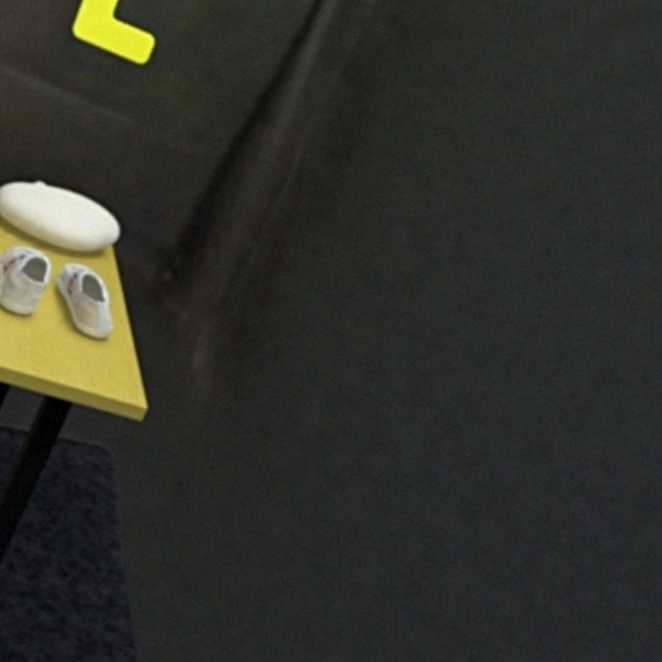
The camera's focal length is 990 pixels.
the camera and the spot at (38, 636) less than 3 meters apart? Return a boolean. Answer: true
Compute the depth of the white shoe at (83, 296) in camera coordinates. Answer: around 1.60 meters
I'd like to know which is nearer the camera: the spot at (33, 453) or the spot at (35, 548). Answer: the spot at (33, 453)
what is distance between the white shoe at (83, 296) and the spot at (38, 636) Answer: around 0.84 meters
